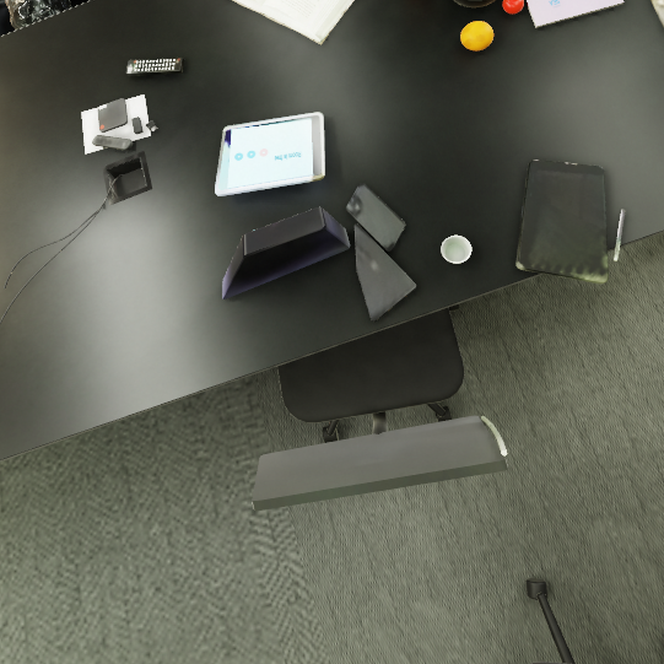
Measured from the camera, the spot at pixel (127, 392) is 1.41 m away.
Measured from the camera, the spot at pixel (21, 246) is 1.50 m away.
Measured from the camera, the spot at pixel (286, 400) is 1.63 m away.
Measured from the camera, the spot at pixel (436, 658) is 1.96 m away.
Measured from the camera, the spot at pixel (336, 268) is 1.40 m away.
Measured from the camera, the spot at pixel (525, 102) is 1.40 m away.
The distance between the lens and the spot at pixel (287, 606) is 2.02 m.
